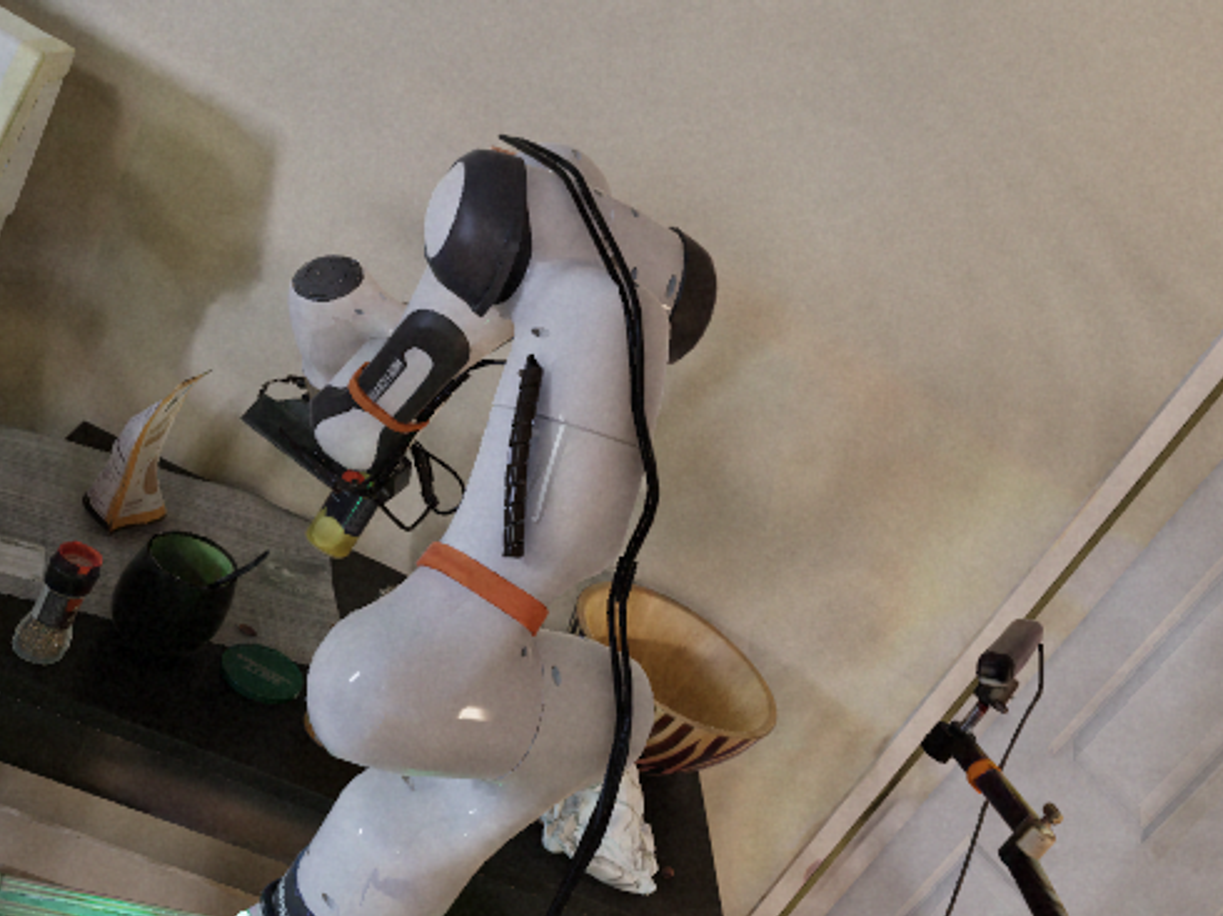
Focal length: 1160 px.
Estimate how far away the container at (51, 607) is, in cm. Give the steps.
Physical size: about 12.1 cm
Edges: (31, 661), (87, 544)
Apparent size = sqrt((87 - 31)^2 + (661 - 544)^2) = 130 px
Depth = focal length * physical size / apparent size = 1160 * 12.1 / 130 = 108.0 cm
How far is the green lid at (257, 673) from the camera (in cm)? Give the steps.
Physical size: about 8.6 cm
Edges: (222, 673), (301, 673)
Apparent size = 301 - 222 = 79 px
Depth = focal length * physical size / apparent size = 1160 * 8.6 / 79 = 126.3 cm
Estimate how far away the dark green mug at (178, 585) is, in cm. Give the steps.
Physical size: about 13.1 cm
Edges: (144, 653), (203, 536)
Apparent size = sqrt((203 - 144)^2 + (653 - 536)^2) = 131 px
Depth = focal length * physical size / apparent size = 1160 * 13.1 / 131 = 116.0 cm
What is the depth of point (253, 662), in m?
1.254
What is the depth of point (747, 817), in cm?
189.4
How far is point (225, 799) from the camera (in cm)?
117.4
